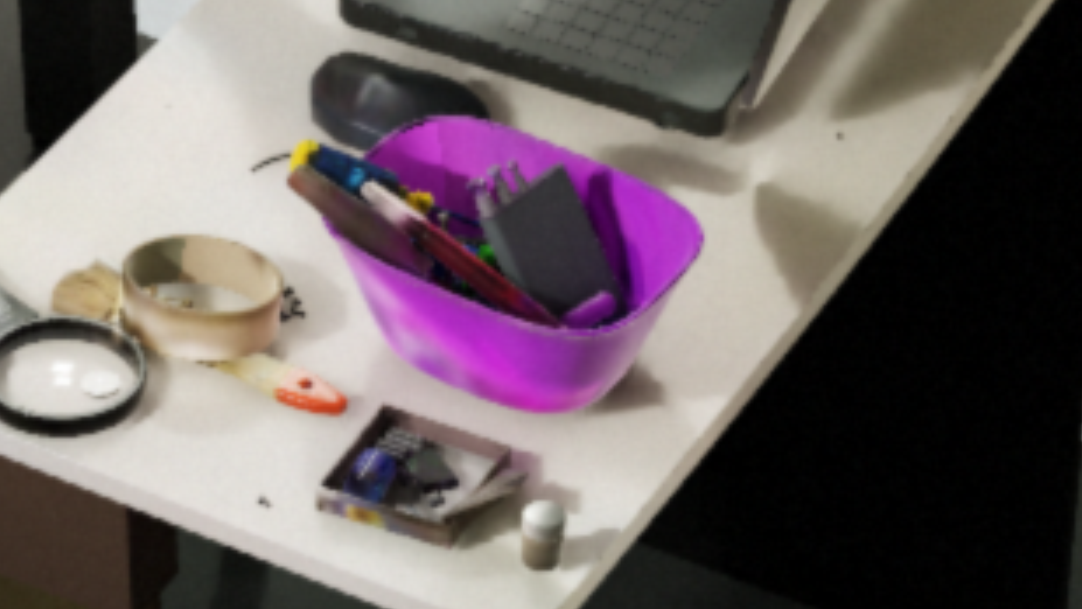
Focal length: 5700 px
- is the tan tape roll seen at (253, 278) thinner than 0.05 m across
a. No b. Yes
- a
